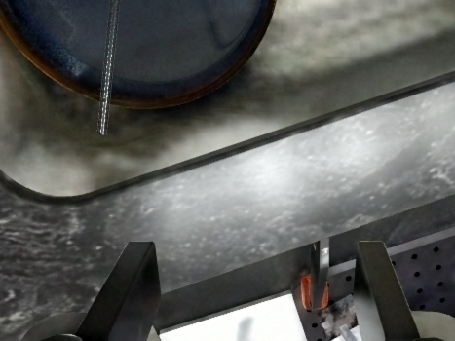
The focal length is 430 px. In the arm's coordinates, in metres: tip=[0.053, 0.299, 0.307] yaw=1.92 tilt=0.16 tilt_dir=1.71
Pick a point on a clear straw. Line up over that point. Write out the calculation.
Clear straw: pixel (113, 18)
Going straight down, the gripper lands at: (222, 73)
Offset right in the picture ≈ -0.081 m
Offset up in the picture ≈ 0.046 m
Picture right, in the arm's axes = (cos(yaw), sin(yaw)) = (cos(1.92), sin(1.92)) = (-0.342, 0.940)
Picture up, in the arm's axes = (-sin(yaw), cos(yaw)) = (-0.940, -0.342)
Move = offset right × picture right + offset up × picture up = -0.081 × (-0.342, 0.940) + 0.046 × (-0.940, -0.342) = (-0.016, -0.092) m
Target = tip + move = (0.053, 0.299) + (-0.016, -0.092) = (0.037, 0.207) m
Distance to move = √((-0.016)² + (-0.092)²) = 0.093 m
Lined up before moving (within 0.02 m)? 0.093 ≥ 0.02, so no
